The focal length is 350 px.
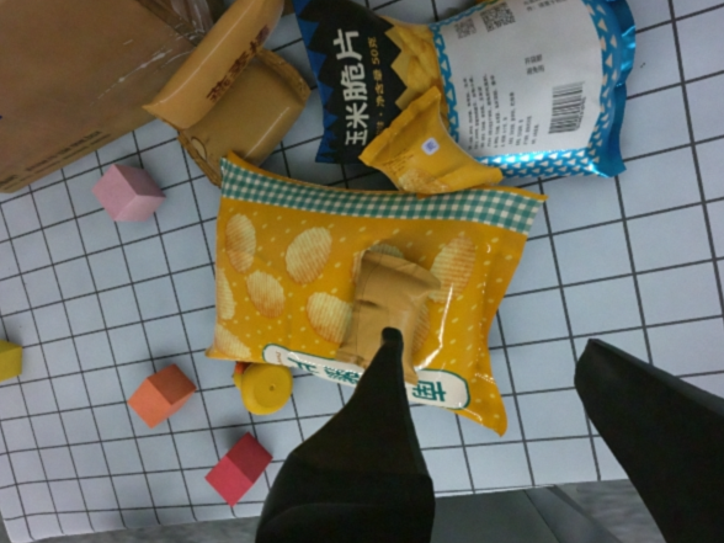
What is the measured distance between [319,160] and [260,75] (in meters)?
0.076

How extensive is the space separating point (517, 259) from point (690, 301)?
0.134 m

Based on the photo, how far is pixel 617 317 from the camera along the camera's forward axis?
25.7 centimetres

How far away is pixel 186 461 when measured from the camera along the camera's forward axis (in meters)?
0.368

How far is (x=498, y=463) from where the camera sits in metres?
0.293

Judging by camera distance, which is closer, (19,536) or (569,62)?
(569,62)

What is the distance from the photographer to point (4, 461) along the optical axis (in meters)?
0.428

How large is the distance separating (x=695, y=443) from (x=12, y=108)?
15.11 inches

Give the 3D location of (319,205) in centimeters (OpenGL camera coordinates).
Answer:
(-2.9, 4.6, -24.4)

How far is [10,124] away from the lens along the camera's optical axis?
10.05 inches

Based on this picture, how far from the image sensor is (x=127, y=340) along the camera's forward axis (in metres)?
0.367

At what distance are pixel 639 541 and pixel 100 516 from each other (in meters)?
1.300

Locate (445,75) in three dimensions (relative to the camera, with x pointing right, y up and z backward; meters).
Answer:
(0.055, 0.129, -0.229)

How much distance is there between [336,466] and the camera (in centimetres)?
4.9

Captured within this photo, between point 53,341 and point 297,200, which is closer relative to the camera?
point 297,200

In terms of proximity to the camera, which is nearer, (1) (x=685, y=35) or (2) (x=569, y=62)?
(2) (x=569, y=62)

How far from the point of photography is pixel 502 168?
241 mm
